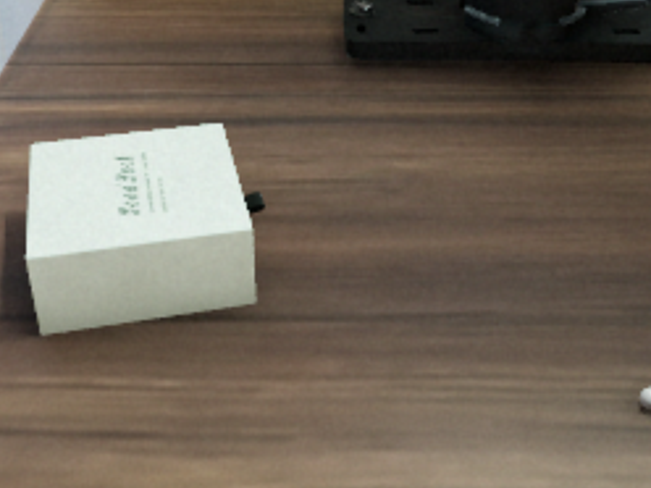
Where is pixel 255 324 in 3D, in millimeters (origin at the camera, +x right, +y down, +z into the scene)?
(-25, 28, 358)

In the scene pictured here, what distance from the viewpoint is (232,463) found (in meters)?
0.31

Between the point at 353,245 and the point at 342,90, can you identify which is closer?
the point at 353,245

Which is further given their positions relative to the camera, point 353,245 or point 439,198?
point 439,198

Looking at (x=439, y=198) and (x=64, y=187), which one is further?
(x=439, y=198)

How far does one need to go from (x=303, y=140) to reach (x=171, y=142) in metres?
0.09

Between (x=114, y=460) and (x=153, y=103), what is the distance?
23.0 centimetres

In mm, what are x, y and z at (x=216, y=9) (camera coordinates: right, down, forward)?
(-67, -144, 588)

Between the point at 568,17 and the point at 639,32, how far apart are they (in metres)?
0.04

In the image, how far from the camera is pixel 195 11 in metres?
0.58

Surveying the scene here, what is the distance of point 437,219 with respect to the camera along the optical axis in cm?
41.1

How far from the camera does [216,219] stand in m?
0.35

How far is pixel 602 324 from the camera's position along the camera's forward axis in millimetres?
359

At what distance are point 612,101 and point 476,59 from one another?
0.248 feet

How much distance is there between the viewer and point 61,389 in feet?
1.09

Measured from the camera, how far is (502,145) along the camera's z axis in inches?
18.07

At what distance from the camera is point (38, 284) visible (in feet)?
1.11
